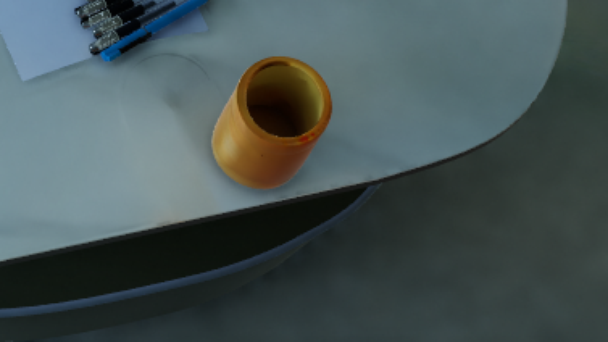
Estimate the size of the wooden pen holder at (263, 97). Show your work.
Physical span ~ 14.0 cm
Opposite edges: (238, 183), (305, 63)
Span in the image = sqrt((305 - 238)**2 + (183 - 63)**2) = 137 px
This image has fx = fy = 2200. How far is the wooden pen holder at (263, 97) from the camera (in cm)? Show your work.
Depth = focal length * physical span / span in the image = 2200 * 14.0 / 137 = 224.8 cm
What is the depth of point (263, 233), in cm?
251.9
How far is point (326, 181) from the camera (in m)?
2.205
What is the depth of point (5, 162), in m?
2.160
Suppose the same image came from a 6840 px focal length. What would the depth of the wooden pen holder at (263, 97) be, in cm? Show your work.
Depth = focal length * physical span / span in the image = 6840 * 14.0 / 137 = 699.0 cm
